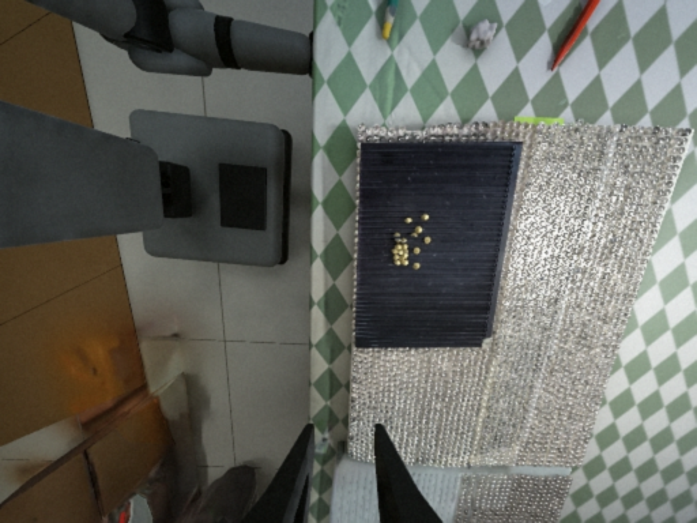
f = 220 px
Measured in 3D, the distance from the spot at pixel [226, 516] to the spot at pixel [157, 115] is 1.651 m.
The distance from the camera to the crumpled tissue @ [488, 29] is 0.185 m.
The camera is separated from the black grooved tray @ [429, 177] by 0.200 m.
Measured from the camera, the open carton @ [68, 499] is 0.983 m away.
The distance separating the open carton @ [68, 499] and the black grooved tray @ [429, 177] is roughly 1.879 m.
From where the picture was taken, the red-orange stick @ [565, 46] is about 0.195 m away.
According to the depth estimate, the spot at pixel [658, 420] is 0.300 m from the camera.
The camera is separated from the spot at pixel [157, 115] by 0.681 m.
